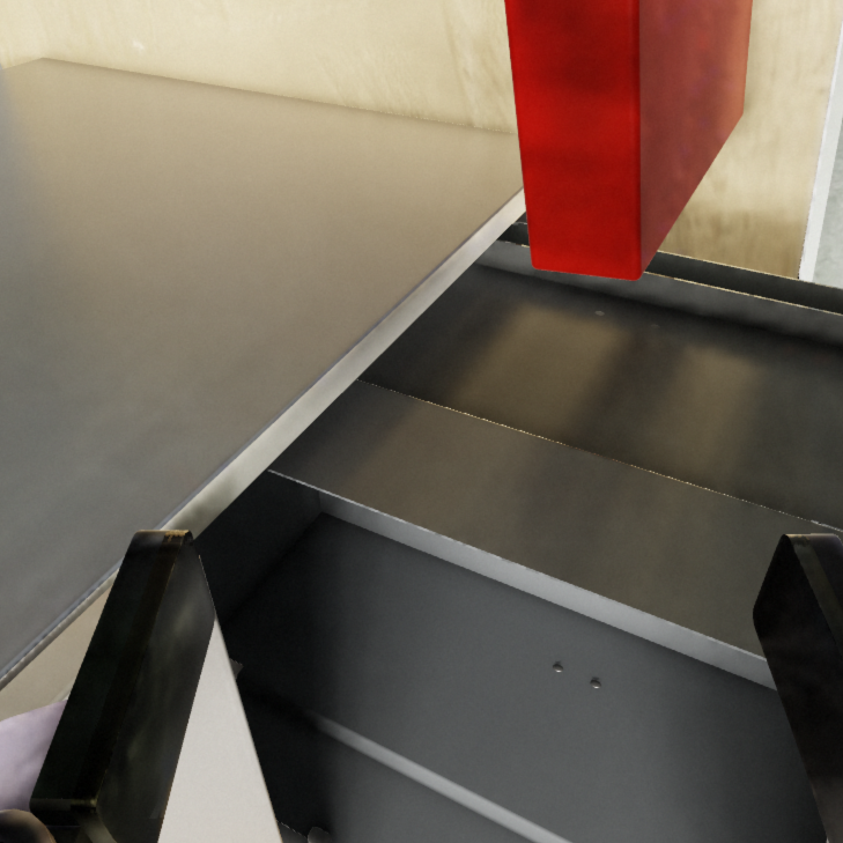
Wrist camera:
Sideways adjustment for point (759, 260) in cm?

17.5 cm to the right

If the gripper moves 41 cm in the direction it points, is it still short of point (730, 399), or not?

no

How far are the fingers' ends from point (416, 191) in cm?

31.2 cm

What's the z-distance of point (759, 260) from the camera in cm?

46.3 cm

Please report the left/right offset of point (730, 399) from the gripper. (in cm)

11.4 cm to the right

